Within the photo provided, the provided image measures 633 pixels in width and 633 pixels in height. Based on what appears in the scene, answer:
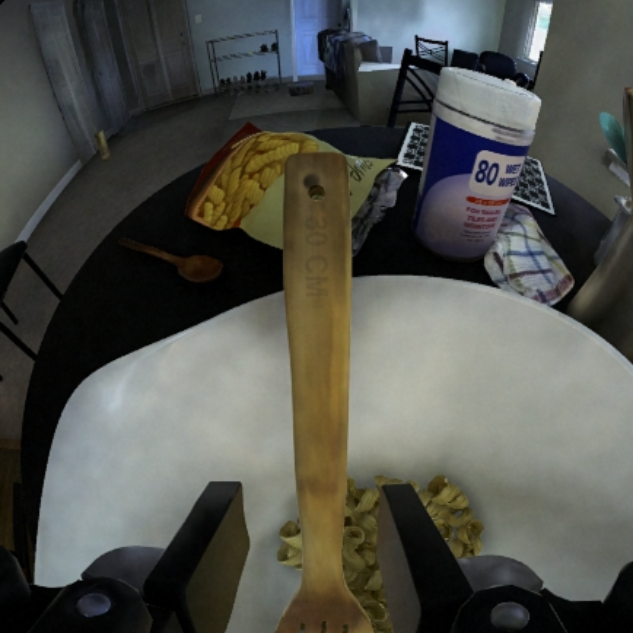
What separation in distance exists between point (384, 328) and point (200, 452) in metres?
0.108

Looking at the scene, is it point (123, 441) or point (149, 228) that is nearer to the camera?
point (123, 441)

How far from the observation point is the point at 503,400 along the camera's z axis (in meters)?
0.146

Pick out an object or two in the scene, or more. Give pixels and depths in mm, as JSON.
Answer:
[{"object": "wooden spoon", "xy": [315, 423], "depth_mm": 111}]

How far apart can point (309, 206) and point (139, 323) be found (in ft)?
0.945

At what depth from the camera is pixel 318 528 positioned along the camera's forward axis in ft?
0.361

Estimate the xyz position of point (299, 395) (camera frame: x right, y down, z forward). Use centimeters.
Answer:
(-0.6, 2.9, 11.2)

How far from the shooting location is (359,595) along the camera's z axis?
0.481 feet

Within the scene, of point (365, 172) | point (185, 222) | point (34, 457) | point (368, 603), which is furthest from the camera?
point (185, 222)

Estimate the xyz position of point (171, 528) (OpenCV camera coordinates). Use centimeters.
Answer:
(-7.5, 10.8, 12.3)

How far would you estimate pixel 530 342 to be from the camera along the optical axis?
0.400ft

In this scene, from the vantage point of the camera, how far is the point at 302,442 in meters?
0.111

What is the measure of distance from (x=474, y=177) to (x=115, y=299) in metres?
0.429

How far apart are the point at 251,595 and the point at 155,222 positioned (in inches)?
18.94

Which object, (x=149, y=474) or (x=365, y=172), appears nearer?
(x=149, y=474)

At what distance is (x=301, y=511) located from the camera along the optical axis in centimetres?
11.1

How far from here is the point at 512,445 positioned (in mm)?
152

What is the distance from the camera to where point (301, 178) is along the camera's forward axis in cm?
11.4
